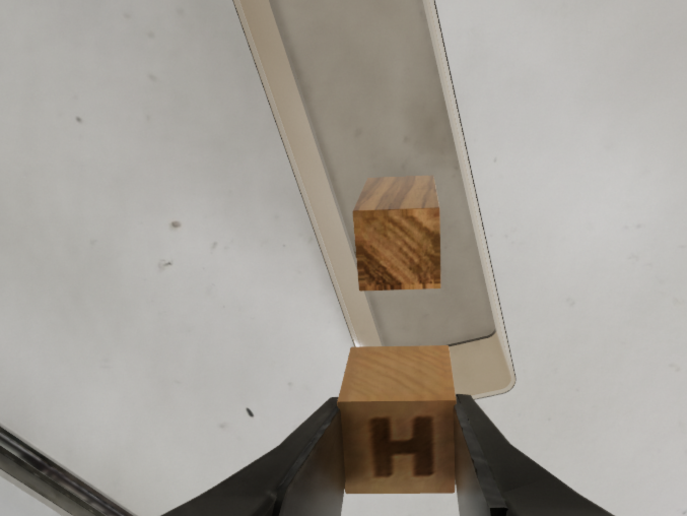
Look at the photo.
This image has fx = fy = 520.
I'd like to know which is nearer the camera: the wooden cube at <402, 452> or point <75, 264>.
the wooden cube at <402, 452>
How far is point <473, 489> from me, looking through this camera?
~8.7 centimeters
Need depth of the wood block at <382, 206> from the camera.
~17.6 centimeters
